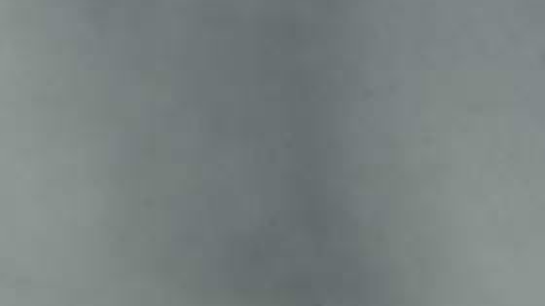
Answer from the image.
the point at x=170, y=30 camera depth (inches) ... 11
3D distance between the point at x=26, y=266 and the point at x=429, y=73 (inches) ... 5
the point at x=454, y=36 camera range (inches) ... 11
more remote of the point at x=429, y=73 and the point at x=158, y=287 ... point at x=158, y=287
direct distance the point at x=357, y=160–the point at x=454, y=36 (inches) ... 2
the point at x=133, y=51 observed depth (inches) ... 12
